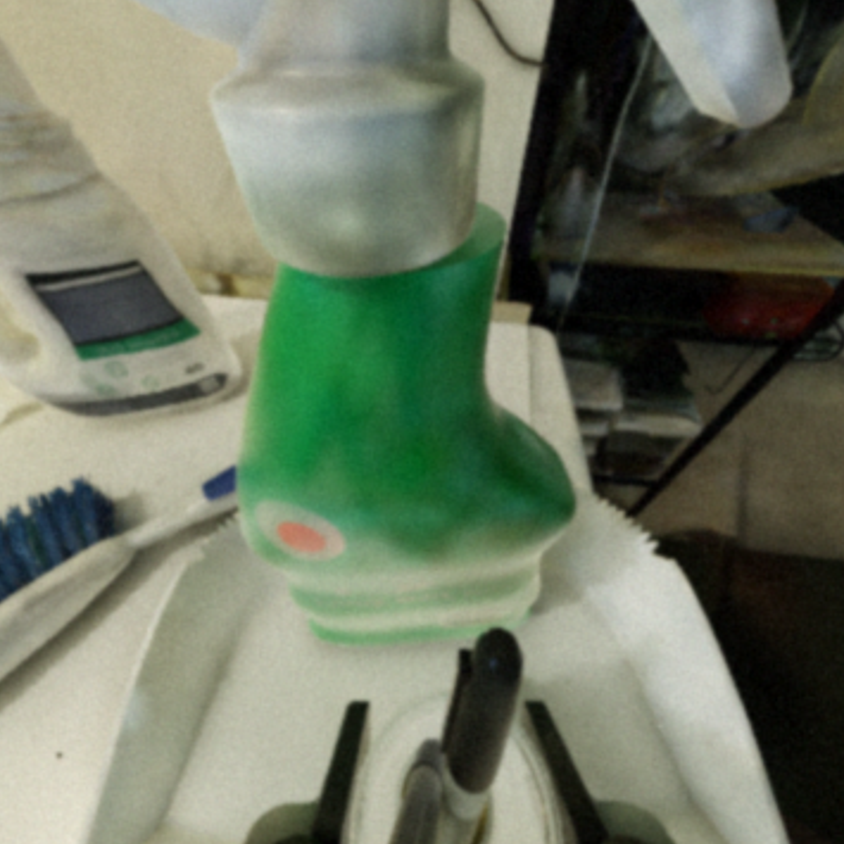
**Question:** What's the left-right separation from the fingertips to the white bottle @ 146,350?
**Answer:** 20 centimeters to the left to line up with the white bottle @ 146,350.

**Question:** In this picture, how far from the camera is the white bottle @ 146,350?
**Answer:** 26 centimeters or so.

